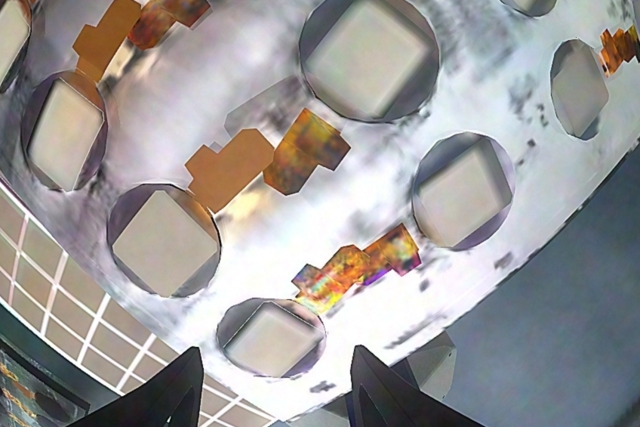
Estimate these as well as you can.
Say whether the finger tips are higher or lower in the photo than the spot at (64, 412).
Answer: higher
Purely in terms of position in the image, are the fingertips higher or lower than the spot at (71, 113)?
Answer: lower
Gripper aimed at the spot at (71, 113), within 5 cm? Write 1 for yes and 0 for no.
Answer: 0
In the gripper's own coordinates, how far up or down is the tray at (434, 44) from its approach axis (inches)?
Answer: up 4.2
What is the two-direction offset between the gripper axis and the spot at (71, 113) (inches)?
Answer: left 2.5, up 3.6
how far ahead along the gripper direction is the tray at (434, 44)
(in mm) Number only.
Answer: 7
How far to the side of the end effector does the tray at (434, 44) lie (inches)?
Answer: right 2.0
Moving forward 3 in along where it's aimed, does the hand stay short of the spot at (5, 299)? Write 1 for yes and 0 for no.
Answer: 0
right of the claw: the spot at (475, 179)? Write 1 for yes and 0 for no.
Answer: 1
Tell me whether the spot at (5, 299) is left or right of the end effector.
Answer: left
